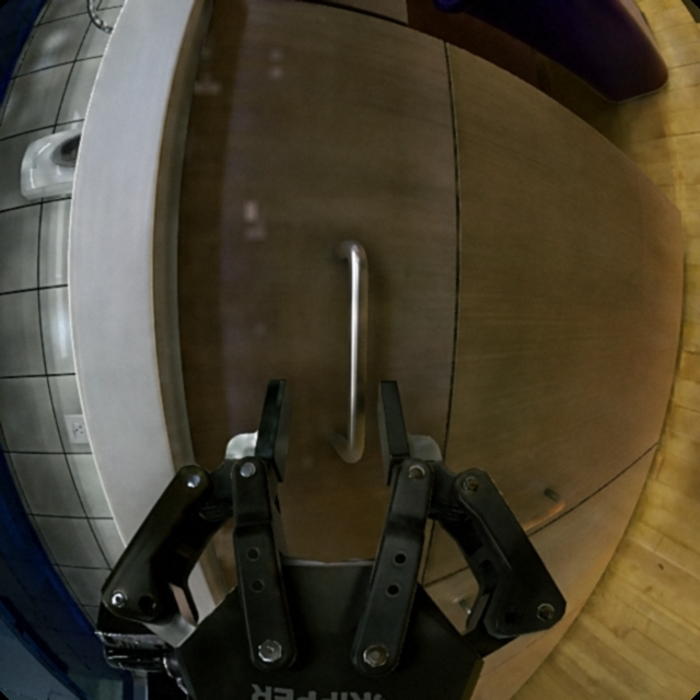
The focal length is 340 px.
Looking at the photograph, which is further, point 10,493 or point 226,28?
point 10,493

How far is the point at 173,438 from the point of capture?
131 millimetres

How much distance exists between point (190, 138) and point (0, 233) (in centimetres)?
84.0

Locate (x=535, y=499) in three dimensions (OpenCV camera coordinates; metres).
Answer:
(0.181, 0.146, 0.273)

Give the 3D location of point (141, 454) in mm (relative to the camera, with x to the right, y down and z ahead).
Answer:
(-87, 44, 118)

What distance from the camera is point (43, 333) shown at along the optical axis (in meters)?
0.547

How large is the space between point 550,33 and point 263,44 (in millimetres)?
580

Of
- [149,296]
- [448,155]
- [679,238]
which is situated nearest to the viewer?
[149,296]

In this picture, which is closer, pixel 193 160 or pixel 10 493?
pixel 193 160

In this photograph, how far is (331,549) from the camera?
196 millimetres

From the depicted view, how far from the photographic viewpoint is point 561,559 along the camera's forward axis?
34.8 centimetres

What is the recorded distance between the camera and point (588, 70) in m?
0.387

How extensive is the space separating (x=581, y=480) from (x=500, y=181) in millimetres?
336

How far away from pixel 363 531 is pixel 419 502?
0.436 ft

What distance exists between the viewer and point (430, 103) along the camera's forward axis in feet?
0.542

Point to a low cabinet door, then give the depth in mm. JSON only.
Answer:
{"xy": [572, 240], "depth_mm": 229}

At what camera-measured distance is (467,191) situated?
184 millimetres

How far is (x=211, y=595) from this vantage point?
14.0 cm
